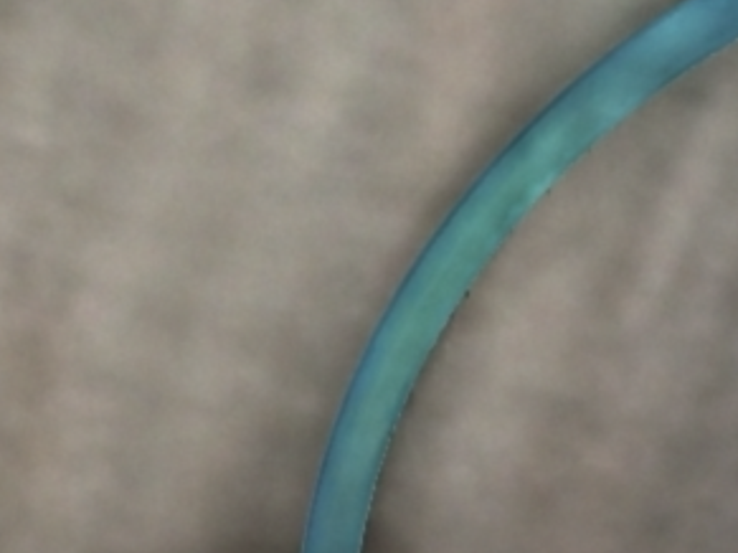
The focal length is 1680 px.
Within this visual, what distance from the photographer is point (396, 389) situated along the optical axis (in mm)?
138

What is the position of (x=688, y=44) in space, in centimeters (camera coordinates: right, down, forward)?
(2.5, -1.8, 13.1)

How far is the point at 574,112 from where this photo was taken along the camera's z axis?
0.435 feet

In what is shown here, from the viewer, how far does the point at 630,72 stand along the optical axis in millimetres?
132

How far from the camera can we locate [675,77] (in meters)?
0.13

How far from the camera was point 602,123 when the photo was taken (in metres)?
0.13

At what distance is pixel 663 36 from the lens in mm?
132

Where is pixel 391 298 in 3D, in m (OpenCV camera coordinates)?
(0.002, 0.002, 0.138)

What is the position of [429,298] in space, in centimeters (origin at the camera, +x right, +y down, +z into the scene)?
(0.5, 0.2, 13.6)

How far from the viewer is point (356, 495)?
14.0 centimetres

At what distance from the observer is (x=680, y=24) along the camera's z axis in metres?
0.13

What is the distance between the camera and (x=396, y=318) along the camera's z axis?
13.7cm
